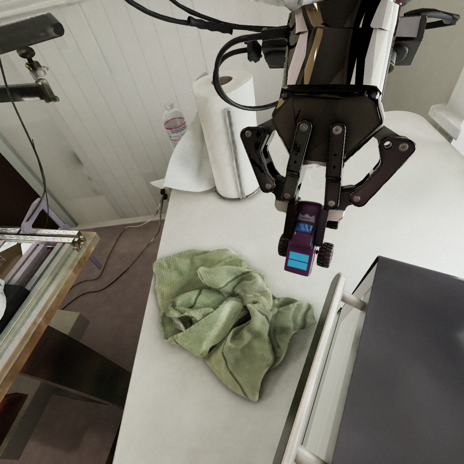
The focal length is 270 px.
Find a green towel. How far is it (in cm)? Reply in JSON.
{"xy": [198, 297], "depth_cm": 52.3}
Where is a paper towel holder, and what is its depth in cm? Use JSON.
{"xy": [238, 162], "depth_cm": 63.4}
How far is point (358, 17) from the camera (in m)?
0.16
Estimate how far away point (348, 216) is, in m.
0.63
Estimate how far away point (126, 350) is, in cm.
128.3
